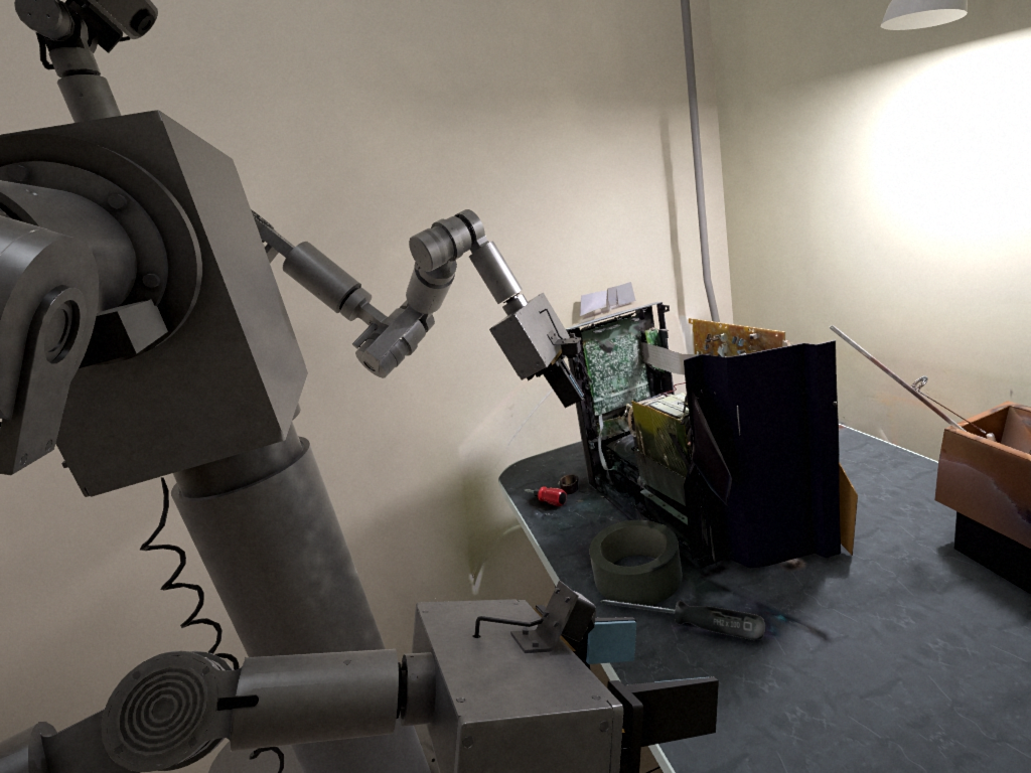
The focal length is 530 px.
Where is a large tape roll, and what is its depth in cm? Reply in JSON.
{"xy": [653, 537], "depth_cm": 75.6}
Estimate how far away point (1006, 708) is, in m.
0.485
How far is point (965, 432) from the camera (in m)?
0.624
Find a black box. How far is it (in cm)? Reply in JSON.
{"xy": [982, 538], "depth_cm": 63.1}
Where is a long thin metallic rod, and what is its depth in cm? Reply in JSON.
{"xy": [900, 380], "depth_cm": 64.2}
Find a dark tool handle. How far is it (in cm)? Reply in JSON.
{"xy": [705, 618], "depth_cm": 62.3}
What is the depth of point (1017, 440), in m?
0.644
